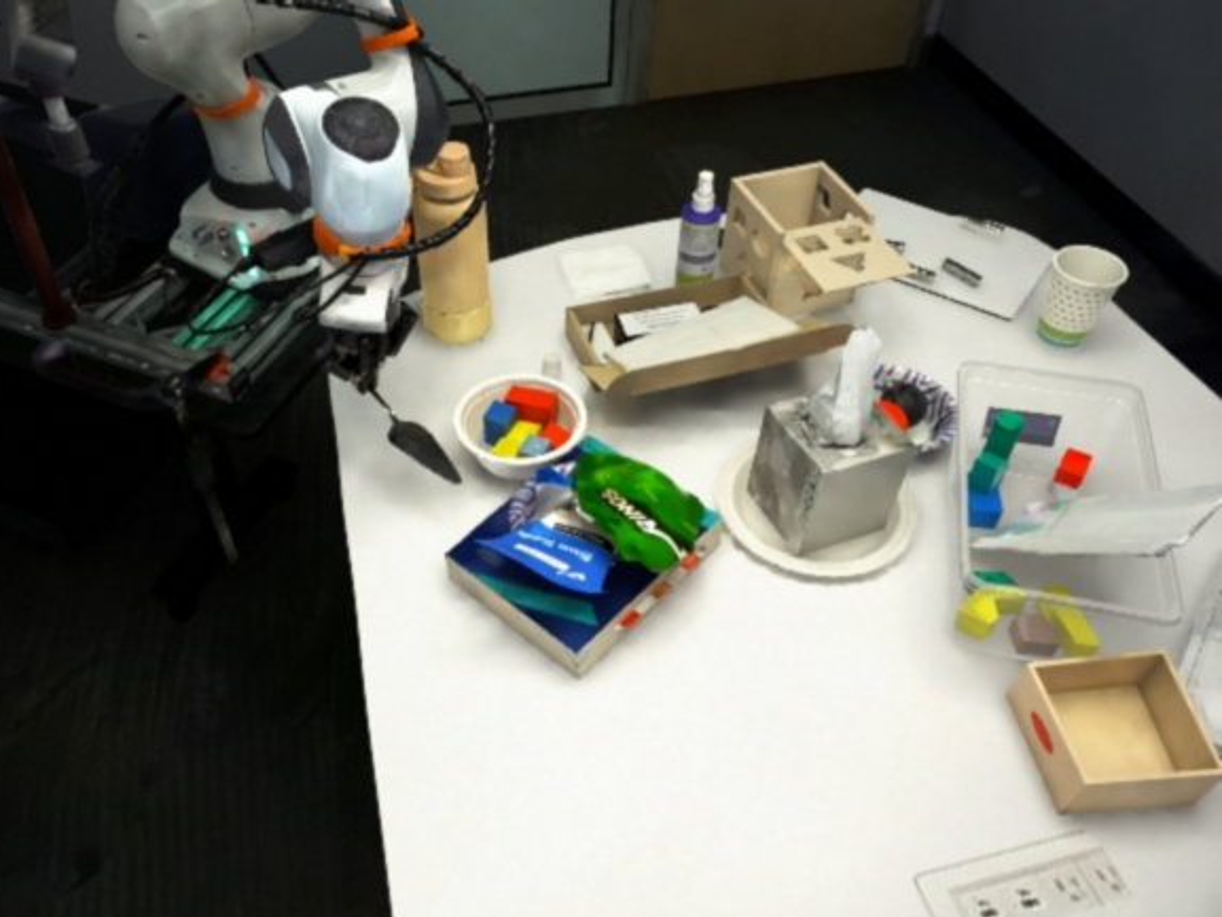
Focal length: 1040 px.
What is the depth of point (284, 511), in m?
2.240
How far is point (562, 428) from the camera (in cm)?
123.0
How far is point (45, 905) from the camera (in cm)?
167.1
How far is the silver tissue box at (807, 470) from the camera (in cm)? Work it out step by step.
Real size ≈ 15.7 cm
Endpoints: (754, 457), (897, 492)
Size in the image = √((897 - 754)² + (492 - 457)²) = 147 px
Distance from the camera = focal length × real size / size in the image = 1040 × 15.7 / 147 = 111.1 cm
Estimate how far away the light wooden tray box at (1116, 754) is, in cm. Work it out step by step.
Real size ≈ 14.3 cm
Endpoints: (1106, 654), (1122, 810)
Size in the image = √((1122 - 1106)² + (810 - 654)²) = 157 px
Distance from the camera = focal length × real size / size in the image = 1040 × 14.3 / 157 = 94.7 cm
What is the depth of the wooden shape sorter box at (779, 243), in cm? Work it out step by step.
Real size ≈ 21.8 cm
Endpoints: (720, 256), (872, 223)
Size in the image = √((872 - 720)² + (256 - 223)²) = 156 px
Distance from the camera = focal length × real size / size in the image = 1040 × 21.8 / 156 = 145.3 cm
